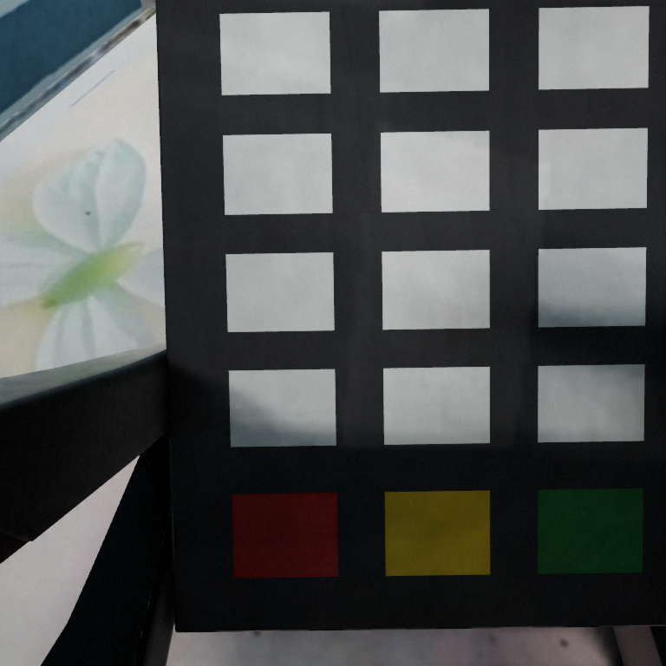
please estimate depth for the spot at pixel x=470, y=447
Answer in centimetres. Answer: 6.5
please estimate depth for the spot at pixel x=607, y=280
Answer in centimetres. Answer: 6.4
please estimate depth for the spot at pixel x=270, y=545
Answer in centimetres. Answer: 6.6
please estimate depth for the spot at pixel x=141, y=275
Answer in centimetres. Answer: 16.9
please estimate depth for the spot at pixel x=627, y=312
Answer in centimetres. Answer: 6.4
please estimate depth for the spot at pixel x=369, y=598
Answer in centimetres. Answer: 6.6
